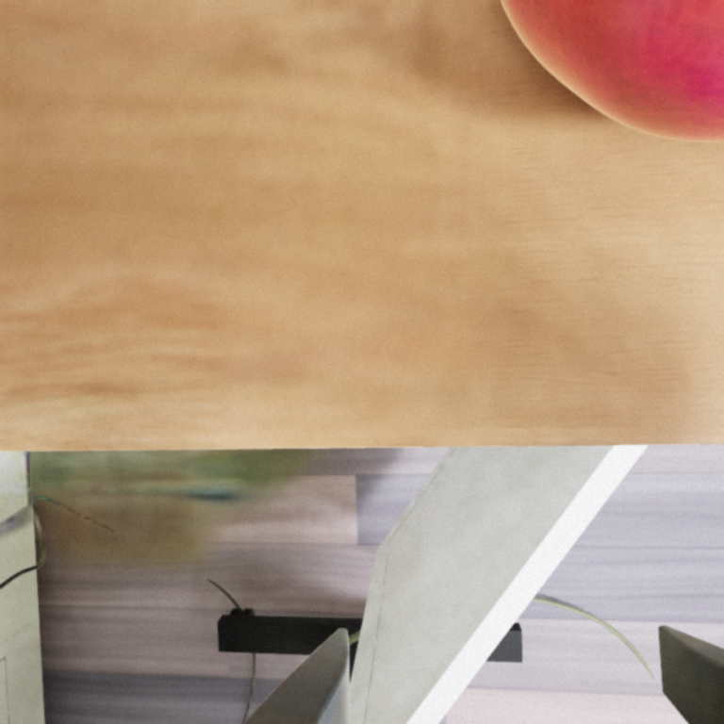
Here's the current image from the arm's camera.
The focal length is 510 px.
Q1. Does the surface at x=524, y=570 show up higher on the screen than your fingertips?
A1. Yes.

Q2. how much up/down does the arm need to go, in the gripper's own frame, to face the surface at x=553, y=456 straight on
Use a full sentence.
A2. The end-effector-frame vertical offset from the gripper line to the surface at x=553, y=456 comes out to 2.6 cm up.

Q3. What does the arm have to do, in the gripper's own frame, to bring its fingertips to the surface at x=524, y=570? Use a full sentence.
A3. In the gripper's own frame, the offset from the fingertips to the surface at x=524, y=570 is 7.4 cm to the right, 4.9 cm down and 24.4 cm forward.

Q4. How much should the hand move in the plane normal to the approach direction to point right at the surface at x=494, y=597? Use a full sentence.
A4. The alignment correction needed for the surface at x=494, y=597 in the gripper frame is 5.5 cm to the right and 7.2 cm down.

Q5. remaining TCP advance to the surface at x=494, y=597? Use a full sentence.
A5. In the pointing direction, the distance still to close between the jaws and the surface at x=494, y=597 is 25.8 cm.

